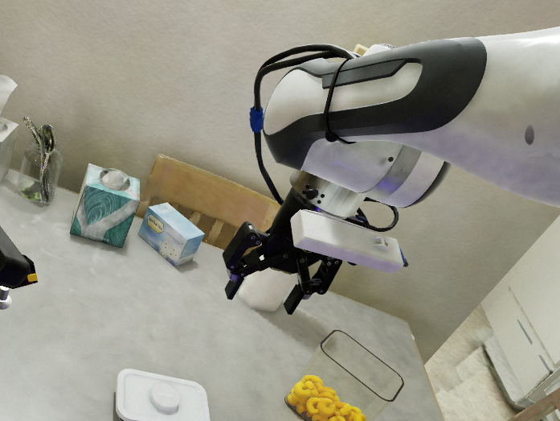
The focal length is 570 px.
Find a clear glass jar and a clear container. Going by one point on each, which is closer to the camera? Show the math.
Clear glass jar: pixel (37, 184), depth ≈ 123.1 cm
Clear container: pixel (365, 390), depth ≈ 97.1 cm
Comparison: 97.1 < 123.1
Answer: clear container
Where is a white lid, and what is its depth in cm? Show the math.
Pixel: (170, 405)
Edge pixels: (115, 394), (208, 410)
Apparent size = √((208 − 115)² + (410 − 394)²) = 94 px
Actual size ≈ 16.1 cm
Distance = focal length × actual size ÷ apparent size = 570 × 16.1 ÷ 94 = 97.6 cm
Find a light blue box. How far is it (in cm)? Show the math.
Pixel: (175, 229)
Edge pixels: (145, 213), (195, 254)
Apparent size = √((195 − 145)² + (254 − 213)²) = 65 px
Actual size ≈ 14.9 cm
Distance = focal length × actual size ÷ apparent size = 570 × 14.9 ÷ 65 = 130.7 cm
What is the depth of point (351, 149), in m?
0.50
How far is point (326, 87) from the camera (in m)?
0.46
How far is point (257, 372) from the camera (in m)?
1.13
